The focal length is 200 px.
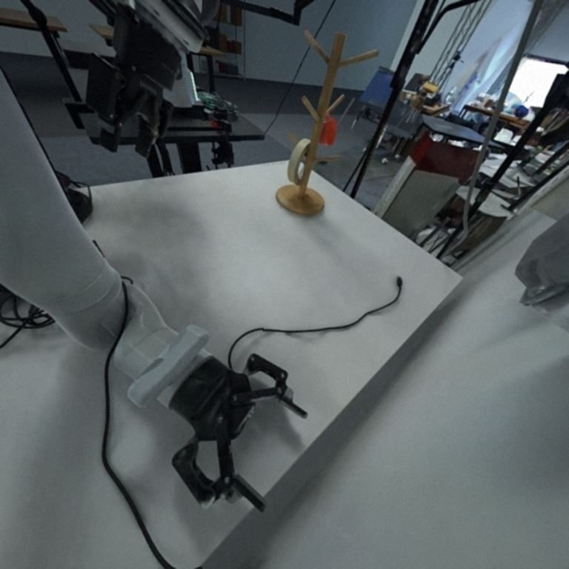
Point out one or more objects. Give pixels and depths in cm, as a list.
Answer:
- black cable [398, 281]: 48.2 cm
- masking tape [295, 178]: 57.1 cm
- wooden mug tree [290, 201]: 61.4 cm
- red cup [331, 132]: 53.9 cm

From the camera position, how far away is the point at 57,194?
0.137 m

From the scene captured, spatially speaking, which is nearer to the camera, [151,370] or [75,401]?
[151,370]

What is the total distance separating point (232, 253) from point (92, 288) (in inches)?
11.00

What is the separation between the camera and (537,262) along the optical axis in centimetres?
9.6

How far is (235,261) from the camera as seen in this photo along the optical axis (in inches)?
17.51

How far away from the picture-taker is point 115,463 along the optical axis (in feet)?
0.752

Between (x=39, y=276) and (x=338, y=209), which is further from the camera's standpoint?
(x=338, y=209)

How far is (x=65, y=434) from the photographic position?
23.6 cm

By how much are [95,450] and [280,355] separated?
25.3 cm

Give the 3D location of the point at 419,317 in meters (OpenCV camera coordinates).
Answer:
(0.304, 0.074, 0.439)

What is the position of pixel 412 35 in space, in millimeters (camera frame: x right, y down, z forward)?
(400, -781, 612)

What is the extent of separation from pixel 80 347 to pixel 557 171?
5.366 ft

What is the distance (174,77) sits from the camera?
295 millimetres

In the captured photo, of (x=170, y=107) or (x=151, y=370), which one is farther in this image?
(x=170, y=107)

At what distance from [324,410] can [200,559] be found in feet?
0.647

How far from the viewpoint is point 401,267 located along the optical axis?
534mm

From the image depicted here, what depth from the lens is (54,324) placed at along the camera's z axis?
306mm
